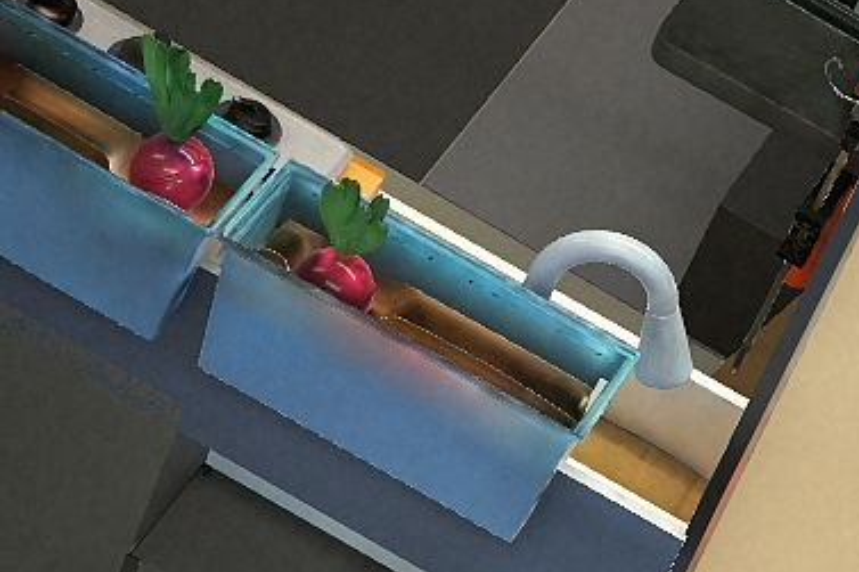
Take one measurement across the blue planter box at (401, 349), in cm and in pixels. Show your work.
True size ≈ 25.2 cm
Endpoints: (225, 250), (573, 446)
Size in pixels = √((573 - 225)² + (446 - 250)²) = 399 px
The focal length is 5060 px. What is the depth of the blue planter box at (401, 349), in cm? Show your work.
Depth = focal length · true size / size in pixels = 5060 · 25.2 / 399 = 319.6 cm
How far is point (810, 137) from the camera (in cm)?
353.0
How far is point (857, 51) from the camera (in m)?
3.60
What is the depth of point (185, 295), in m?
3.27
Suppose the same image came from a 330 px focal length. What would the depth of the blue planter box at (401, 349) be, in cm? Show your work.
Depth = focal length · true size / size in pixels = 330 · 25.2 / 399 = 20.8 cm
